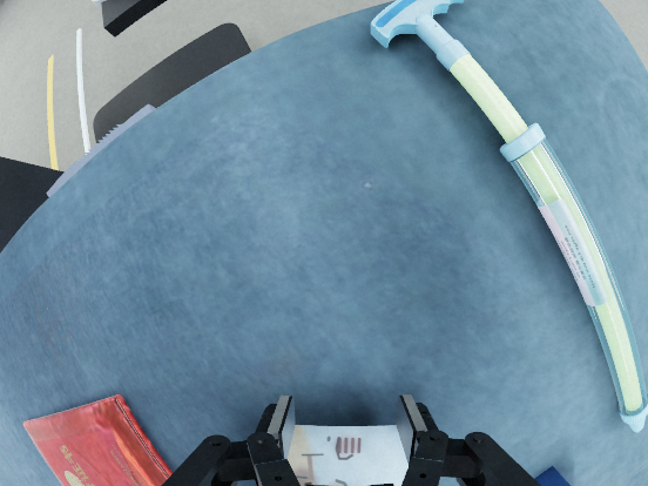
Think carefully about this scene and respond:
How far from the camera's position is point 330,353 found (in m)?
0.178

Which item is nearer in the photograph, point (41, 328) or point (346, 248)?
point (346, 248)

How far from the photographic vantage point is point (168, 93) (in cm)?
76.1

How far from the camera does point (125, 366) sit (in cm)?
18.9

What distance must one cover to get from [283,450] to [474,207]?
168 millimetres

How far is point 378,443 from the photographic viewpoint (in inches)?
5.94

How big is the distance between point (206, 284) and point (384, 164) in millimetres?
131

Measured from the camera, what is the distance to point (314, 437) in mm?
154

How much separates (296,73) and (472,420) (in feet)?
0.856

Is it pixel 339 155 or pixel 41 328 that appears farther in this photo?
pixel 41 328

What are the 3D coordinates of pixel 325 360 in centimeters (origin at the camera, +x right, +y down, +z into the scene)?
(0.1, 7.1, 17.8)

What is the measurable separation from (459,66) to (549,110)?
8.3cm

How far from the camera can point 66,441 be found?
0.186 m

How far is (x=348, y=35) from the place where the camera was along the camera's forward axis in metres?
0.175

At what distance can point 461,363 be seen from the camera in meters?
0.173

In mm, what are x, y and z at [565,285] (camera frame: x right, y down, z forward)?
(165, 31, 166)

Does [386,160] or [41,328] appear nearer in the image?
[386,160]

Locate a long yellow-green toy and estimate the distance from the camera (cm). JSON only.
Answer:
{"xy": [622, 360], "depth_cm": 13.7}
